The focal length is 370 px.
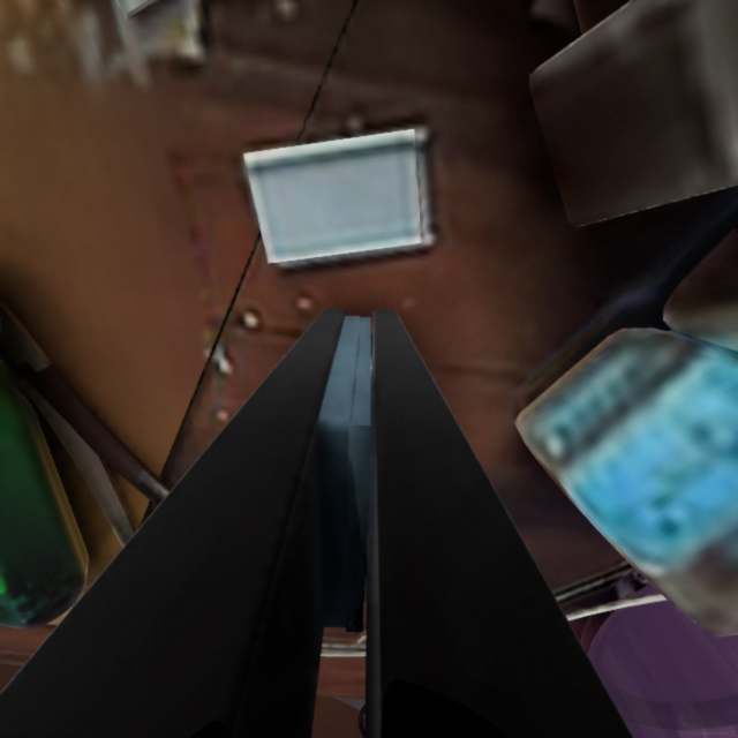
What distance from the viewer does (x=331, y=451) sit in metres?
0.034

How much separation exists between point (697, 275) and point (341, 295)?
0.055m

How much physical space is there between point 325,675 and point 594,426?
11.4 cm

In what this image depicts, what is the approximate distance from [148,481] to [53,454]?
22 mm

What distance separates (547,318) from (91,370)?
9.0 cm

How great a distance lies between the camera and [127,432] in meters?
0.079

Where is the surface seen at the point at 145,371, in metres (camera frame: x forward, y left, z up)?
(0.073, 0.044, -0.001)

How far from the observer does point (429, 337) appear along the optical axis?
0.239 ft

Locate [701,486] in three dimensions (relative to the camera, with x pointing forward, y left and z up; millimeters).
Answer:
(42, -38, -13)

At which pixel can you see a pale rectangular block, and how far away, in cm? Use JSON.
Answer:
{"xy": [343, 180], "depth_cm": 5.9}

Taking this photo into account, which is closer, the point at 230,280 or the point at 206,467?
the point at 206,467

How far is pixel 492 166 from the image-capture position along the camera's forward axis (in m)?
0.062

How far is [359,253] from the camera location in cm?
6.7

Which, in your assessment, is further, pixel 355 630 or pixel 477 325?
pixel 477 325

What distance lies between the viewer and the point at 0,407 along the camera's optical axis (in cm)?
6.3

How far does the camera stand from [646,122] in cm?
3.7

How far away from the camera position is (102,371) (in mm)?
73
